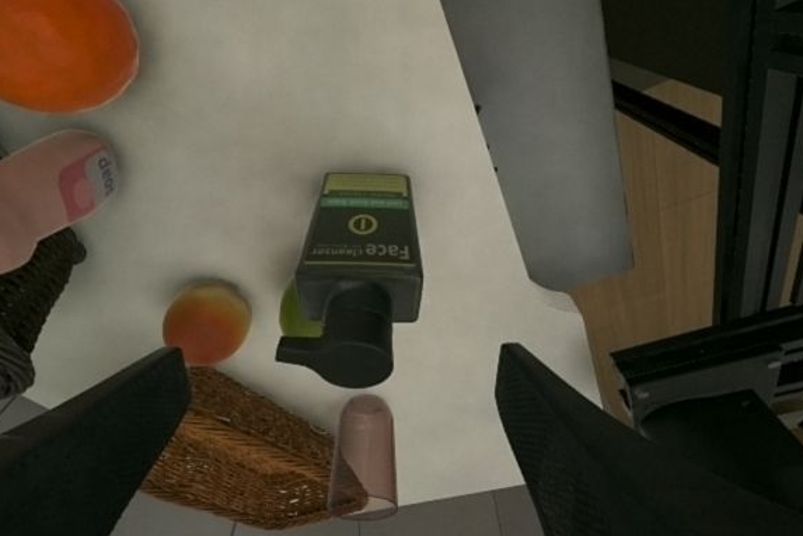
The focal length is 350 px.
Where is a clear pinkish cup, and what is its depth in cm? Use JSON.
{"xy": [367, 466], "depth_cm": 33.6}
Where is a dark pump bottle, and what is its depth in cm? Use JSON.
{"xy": [367, 233], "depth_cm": 18.4}
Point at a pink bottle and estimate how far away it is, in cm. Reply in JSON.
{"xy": [74, 178], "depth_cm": 19.9}
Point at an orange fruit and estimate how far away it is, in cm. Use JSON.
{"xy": [70, 30], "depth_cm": 14.6}
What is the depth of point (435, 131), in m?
0.226
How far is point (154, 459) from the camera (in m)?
0.097
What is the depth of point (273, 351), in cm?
35.9
